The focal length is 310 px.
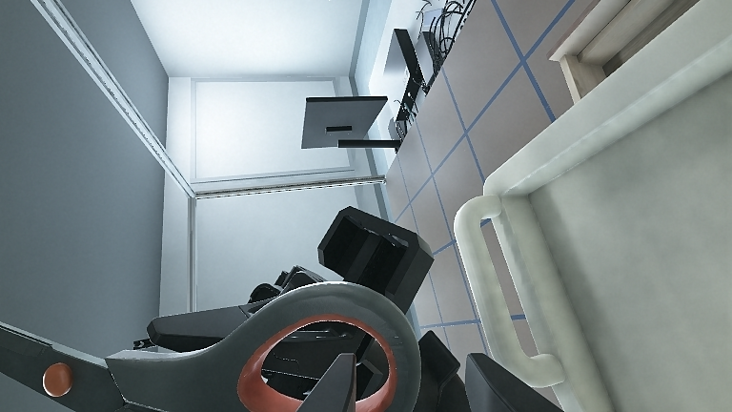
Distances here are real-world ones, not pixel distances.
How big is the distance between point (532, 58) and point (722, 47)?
0.55m

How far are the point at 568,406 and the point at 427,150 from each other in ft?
3.01

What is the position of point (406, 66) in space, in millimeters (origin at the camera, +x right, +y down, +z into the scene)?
(158, -546, 1212)

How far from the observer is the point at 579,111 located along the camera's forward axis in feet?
0.63

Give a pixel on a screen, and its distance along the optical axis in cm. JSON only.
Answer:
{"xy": [324, 128], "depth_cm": 141.4}

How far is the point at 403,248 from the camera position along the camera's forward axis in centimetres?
17.2

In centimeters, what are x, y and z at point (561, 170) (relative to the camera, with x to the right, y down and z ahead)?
(14.7, -2.7, 23.2)

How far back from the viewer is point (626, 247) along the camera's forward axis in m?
0.20

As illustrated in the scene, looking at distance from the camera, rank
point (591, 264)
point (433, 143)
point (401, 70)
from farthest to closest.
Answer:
point (401, 70) → point (433, 143) → point (591, 264)

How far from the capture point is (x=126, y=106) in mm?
807

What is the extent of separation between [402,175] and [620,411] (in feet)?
3.75

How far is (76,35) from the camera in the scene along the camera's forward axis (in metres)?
0.62

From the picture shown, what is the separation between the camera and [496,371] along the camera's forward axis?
69 millimetres

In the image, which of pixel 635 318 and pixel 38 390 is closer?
pixel 38 390

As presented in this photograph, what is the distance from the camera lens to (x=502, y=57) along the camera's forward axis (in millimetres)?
683

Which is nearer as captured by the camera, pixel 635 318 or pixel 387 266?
pixel 387 266

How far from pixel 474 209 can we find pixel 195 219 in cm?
131.3

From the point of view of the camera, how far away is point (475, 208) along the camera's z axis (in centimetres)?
26.3
